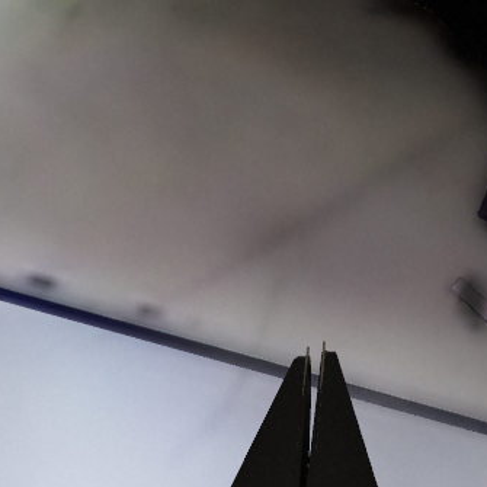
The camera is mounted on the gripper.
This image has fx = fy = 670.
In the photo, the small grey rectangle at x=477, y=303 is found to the right of the gripper.
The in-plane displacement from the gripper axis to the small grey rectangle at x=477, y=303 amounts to 3.3 cm to the right and 3.9 cm down.
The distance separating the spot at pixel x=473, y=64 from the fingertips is 11.8 cm.
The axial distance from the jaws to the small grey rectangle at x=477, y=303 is 5.7 cm.
